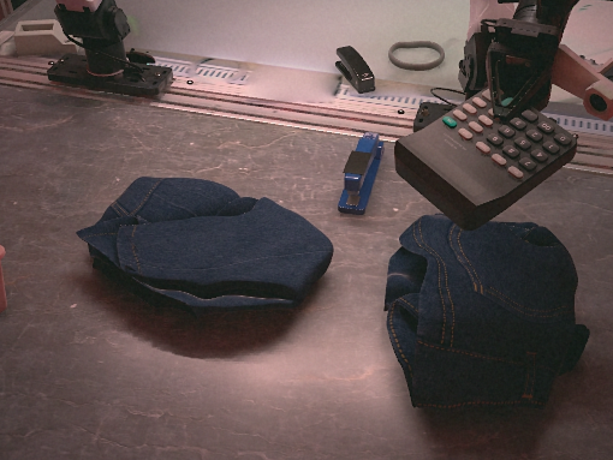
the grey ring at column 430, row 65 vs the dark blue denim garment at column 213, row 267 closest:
the dark blue denim garment
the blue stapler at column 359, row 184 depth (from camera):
1.02 m
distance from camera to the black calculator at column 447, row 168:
0.75 m
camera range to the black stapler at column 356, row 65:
1.28 m
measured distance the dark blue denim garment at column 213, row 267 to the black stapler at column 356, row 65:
0.51 m
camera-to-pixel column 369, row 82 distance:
1.26 m
